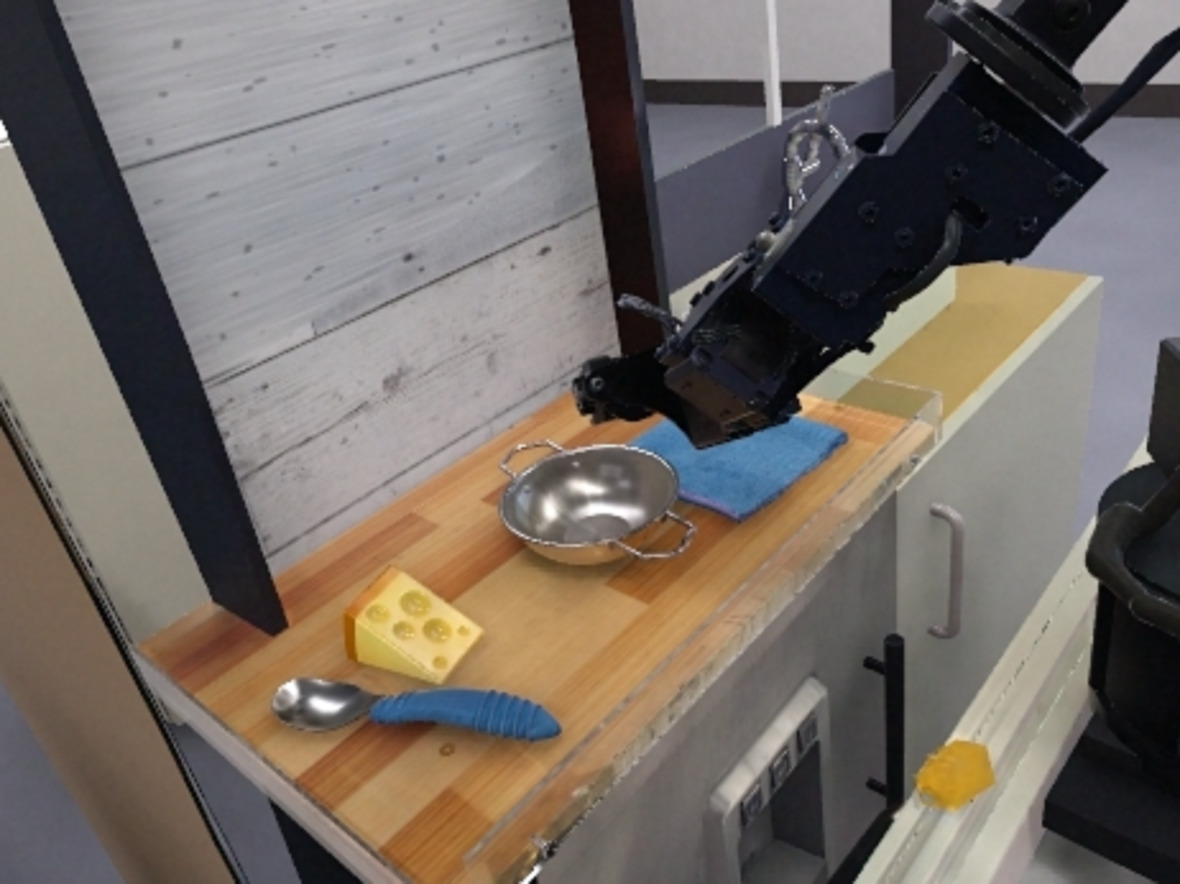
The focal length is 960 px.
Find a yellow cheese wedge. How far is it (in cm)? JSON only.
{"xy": [404, 637], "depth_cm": 44.7}
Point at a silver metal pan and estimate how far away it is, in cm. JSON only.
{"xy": [627, 484], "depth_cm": 54.5}
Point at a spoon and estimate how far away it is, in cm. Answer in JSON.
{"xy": [353, 701], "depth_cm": 43.5}
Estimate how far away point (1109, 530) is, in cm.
30.9
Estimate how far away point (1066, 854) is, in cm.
38.2
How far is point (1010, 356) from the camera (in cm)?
79.7
